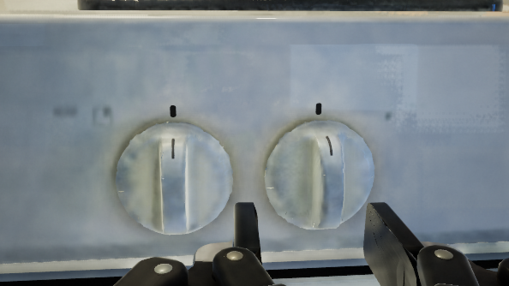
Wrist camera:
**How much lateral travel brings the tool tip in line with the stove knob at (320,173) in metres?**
0.014 to the right

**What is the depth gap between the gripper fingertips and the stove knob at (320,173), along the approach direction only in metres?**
0.049

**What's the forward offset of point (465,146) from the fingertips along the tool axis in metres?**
0.083

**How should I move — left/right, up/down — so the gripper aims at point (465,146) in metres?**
0.098 to the right; 0.007 up

